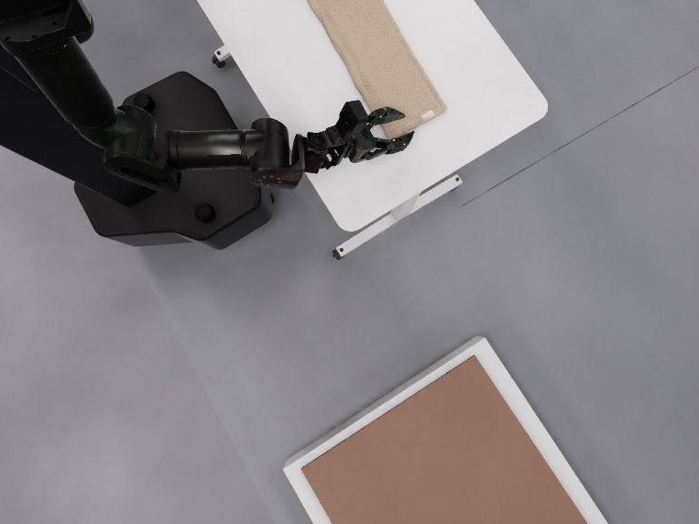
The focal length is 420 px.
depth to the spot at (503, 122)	1.02 meters
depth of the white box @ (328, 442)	1.56 meters
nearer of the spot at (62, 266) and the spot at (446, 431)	the spot at (446, 431)
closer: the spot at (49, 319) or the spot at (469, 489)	the spot at (469, 489)
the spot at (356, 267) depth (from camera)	1.77 meters
